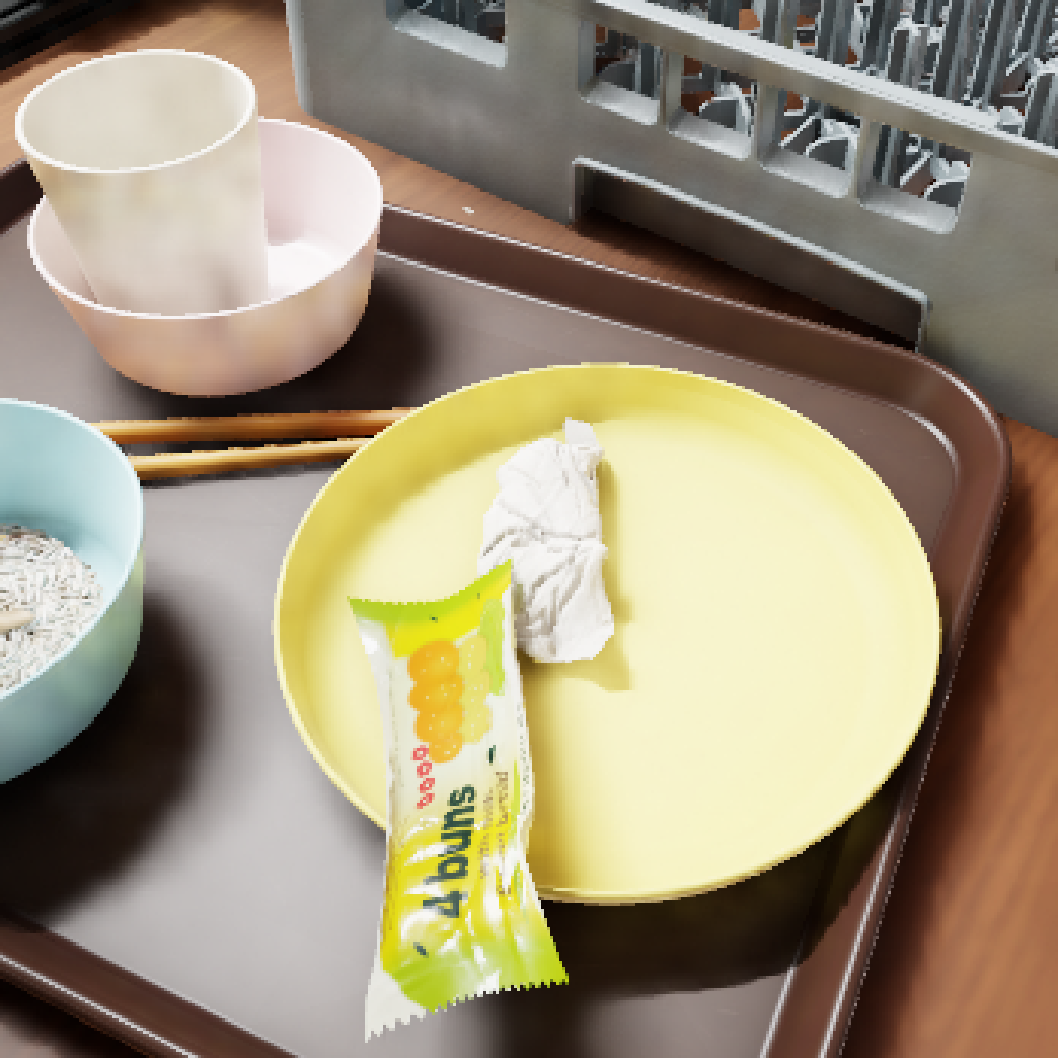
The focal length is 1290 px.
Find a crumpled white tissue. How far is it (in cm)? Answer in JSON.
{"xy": [563, 573], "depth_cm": 37.2}
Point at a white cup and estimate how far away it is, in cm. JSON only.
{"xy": [123, 177], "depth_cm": 39.1}
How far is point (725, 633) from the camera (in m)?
0.376
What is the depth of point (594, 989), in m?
0.307
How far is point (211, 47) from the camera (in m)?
0.634
